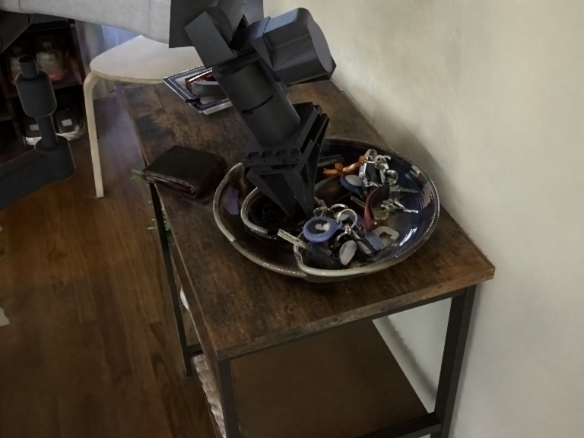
The depth of pixel [176, 83] is 1188 mm.
The camera depth at pixel [231, 263] is 870 mm.
Pixel [475, 253] has a depth from the camera of 870 mm.
The depth of pixel [563, 245] is 712 mm.
In this image, the depth of pixel [367, 416] is roughly 1085 mm.
In this image, the depth of pixel [32, 27] is roughly 2160 mm.
In camera coordinates, pixel [192, 348] has a depth of 1636 mm.
